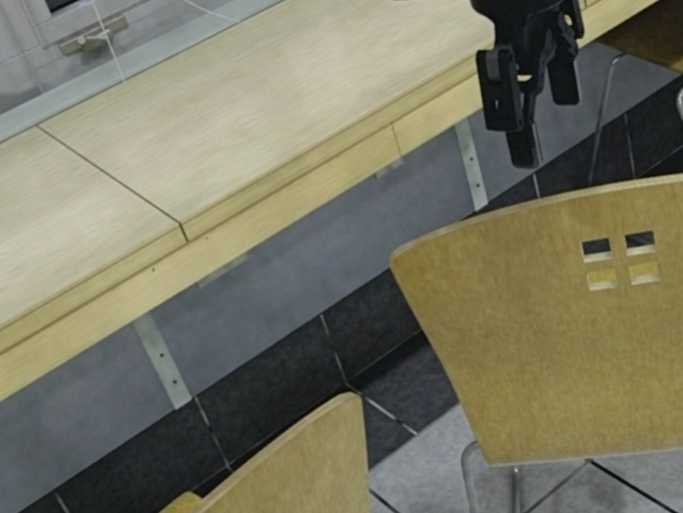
Question: Depth estimate for the spot at pixel (423, 410), please. No need to be exact. Say it as you would aloud.
Answer: One hundred ninety-six centimetres.

Question: What's the extra depth of the spot at pixel (334, 212) beyond the spot at pixel (404, 273)? No need to be exact. Say it as you would aloud.
Answer: Ninety-nine centimetres.

Question: Tell me which of the spot at pixel (219, 198) and the wooden chair at (526, 360) sits nearer to the lens.
Answer: The wooden chair at (526, 360).

Question: Which of these two is further from the camera: the spot at pixel (542, 356), the spot at pixel (339, 346)?
Answer: The spot at pixel (339, 346).

